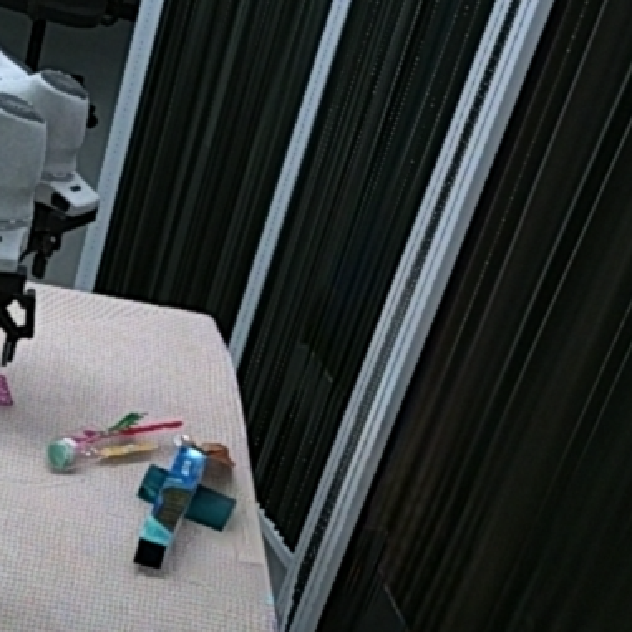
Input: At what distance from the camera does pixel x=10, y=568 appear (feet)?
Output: About 5.7 ft.
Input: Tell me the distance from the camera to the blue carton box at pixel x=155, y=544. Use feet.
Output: About 5.9 ft.
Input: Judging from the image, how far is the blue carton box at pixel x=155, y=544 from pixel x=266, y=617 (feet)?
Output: About 0.6 ft.
